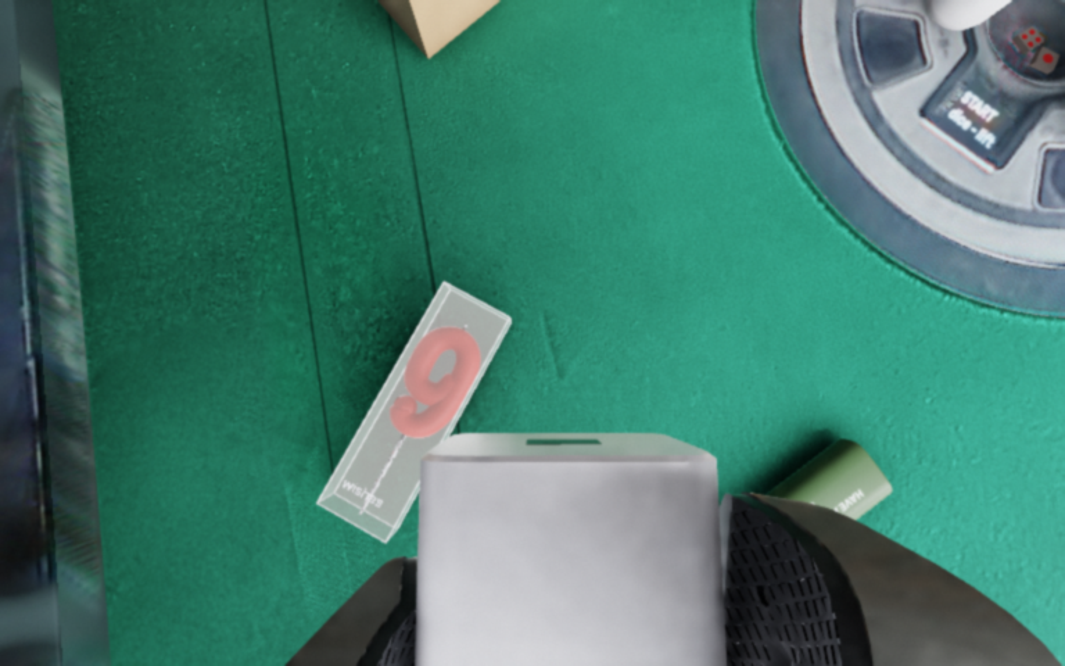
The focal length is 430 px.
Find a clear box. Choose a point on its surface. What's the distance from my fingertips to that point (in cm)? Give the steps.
Where the fingertips would meet: pixel (561, 573), depth ≈ 8.7 cm
Clear box: pixel (409, 407), depth ≈ 15.0 cm
Forward = object depth - fingertip depth = 15.0 - 8.7 = 6.3 cm
Right of the fingertips ≈ -4.9 cm
Down from the fingertips ≈ -2.3 cm
Total distance = √(forward² + right² + down²) = √(6.3² + (-4.9)² + (-2.3)²) = 8.3 cm
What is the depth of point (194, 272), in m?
0.17
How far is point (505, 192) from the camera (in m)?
0.17
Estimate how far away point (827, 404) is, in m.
0.16
